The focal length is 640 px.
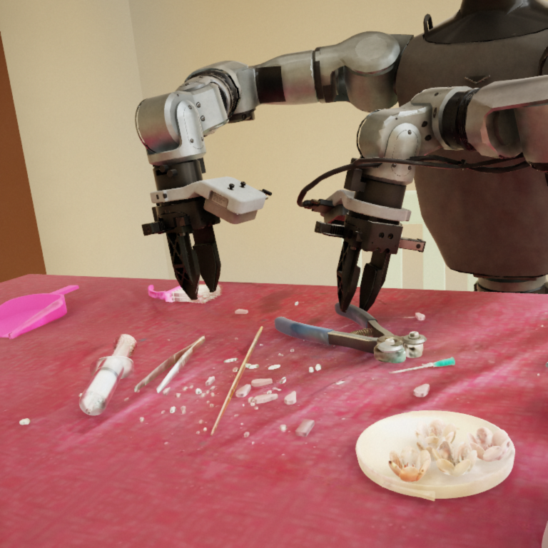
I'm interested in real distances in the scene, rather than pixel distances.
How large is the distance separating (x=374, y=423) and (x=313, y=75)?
0.492m

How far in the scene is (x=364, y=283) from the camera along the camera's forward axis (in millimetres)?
678

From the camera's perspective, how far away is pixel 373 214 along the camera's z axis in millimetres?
623

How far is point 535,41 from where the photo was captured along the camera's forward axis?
65.6 centimetres

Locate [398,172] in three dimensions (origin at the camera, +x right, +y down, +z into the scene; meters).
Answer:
(0.119, -0.097, 0.616)

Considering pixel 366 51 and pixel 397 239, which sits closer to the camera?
pixel 397 239

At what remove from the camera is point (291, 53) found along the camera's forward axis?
800 mm

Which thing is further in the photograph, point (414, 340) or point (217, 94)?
point (217, 94)

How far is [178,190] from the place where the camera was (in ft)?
2.095

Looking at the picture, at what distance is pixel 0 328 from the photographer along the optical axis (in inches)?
31.29

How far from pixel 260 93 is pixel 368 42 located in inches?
5.77

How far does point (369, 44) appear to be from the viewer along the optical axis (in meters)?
0.764

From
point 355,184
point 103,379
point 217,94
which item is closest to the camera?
point 103,379

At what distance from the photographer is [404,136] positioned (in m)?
0.608

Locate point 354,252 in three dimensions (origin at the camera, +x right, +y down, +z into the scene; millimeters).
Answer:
(81, -22, 648)

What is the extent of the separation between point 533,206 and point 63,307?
58.5cm

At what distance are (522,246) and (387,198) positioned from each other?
0.748 feet
